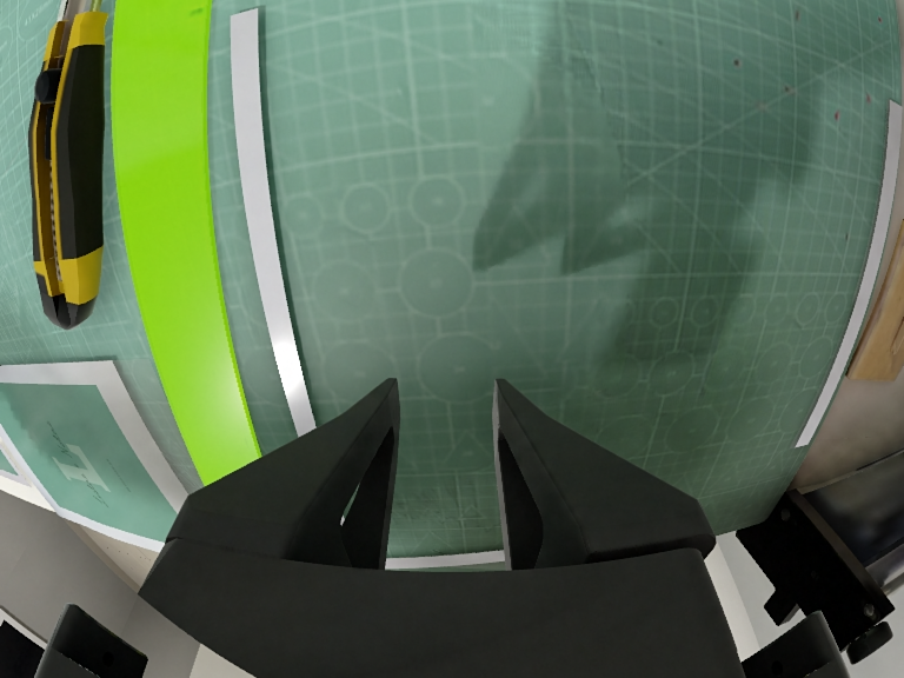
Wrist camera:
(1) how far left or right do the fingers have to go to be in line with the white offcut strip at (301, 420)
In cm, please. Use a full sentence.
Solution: The lateral move that lines the hand up with the white offcut strip at (301, 420) is 7 cm to the left.
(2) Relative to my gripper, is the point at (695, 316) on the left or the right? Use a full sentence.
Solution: Relative to the end effector, the point at (695, 316) falls on the right.
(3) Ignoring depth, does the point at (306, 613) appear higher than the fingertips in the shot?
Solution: No.
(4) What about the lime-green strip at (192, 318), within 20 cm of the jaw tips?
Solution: yes
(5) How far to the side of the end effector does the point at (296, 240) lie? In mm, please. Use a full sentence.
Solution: To line the gripper up with the point at (296, 240), it needs to move 55 mm to the left.
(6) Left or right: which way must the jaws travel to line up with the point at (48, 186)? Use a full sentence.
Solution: The point at (48, 186) lies to the gripper's left.
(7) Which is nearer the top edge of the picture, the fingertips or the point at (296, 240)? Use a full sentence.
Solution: The point at (296, 240) is closer to the top edge than the fingertips.
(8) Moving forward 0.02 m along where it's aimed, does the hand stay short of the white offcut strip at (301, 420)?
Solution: yes
